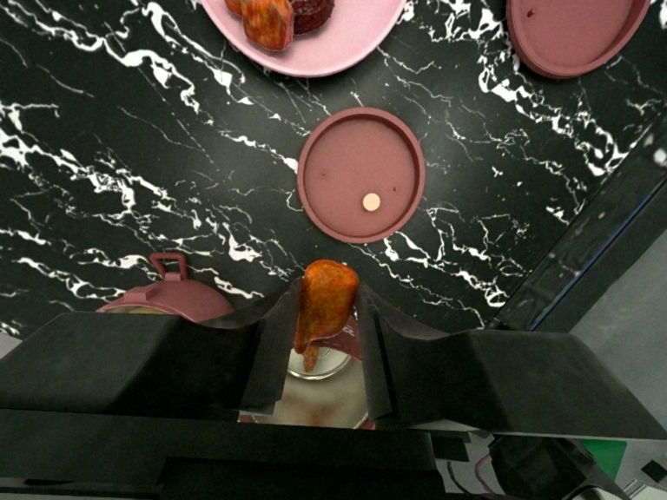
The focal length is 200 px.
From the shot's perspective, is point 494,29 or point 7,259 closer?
point 494,29

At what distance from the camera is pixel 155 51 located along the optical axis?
0.203 metres

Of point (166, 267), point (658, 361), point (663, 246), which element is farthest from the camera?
point (658, 361)

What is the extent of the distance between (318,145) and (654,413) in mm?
739

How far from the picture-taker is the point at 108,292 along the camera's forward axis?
0.854 feet

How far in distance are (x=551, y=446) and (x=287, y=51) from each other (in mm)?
459

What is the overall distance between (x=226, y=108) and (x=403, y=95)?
19.2 cm

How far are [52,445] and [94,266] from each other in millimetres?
352

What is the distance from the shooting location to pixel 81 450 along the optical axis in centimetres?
2.1

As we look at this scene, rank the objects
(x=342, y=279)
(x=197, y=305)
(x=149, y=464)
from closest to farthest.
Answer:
(x=149, y=464) → (x=342, y=279) → (x=197, y=305)

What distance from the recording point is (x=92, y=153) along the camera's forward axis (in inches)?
8.72

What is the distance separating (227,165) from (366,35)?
0.193 m

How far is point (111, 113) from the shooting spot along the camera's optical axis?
21.3 cm

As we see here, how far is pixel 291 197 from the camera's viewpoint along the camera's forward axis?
243 mm

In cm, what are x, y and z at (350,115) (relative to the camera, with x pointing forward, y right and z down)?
(21.2, 1.8, -14.1)

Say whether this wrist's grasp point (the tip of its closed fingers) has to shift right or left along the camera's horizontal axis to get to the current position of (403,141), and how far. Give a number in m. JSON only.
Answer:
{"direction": "right", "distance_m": 0.083}

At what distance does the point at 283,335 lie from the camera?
100 millimetres

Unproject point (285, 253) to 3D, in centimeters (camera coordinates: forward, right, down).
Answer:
(25.9, -6.2, 0.4)

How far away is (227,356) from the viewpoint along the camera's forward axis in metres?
0.051

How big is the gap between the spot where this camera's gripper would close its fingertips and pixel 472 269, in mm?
238

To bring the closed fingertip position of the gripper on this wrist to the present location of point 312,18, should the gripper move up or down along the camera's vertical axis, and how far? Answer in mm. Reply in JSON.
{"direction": "up", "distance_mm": 230}

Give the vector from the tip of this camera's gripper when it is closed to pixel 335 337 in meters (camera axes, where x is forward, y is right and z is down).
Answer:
(0.058, 0.006, 0.066)

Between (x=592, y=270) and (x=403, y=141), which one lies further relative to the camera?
(x=592, y=270)

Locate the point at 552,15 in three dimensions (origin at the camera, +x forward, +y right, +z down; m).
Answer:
(0.210, 0.227, -0.243)

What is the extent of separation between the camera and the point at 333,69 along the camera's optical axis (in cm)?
18.8

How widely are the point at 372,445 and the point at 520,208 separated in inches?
13.53

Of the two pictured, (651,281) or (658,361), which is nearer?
(651,281)
